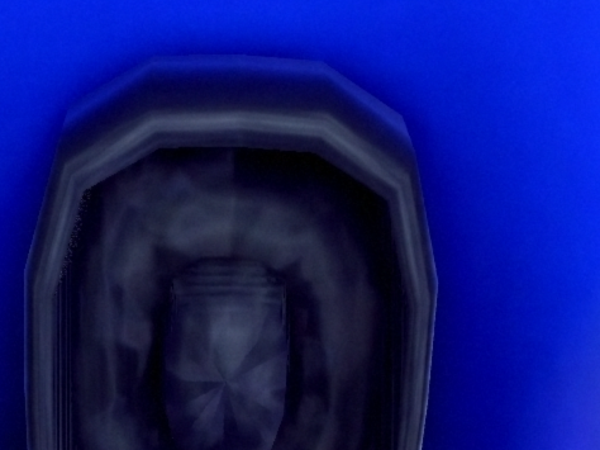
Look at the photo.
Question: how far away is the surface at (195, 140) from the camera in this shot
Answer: The camera's distance to the surface at (195, 140) comes out to 10.7cm.

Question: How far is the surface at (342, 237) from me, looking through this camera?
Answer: From the viewpoint of this photo, the surface at (342, 237) is 12.0cm away.

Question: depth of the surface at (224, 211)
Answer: The surface at (224, 211) has a depth from the camera of 11.9cm.

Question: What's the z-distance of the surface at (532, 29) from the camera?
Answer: The estimated depth of the surface at (532, 29) from the camera is 11.9cm.

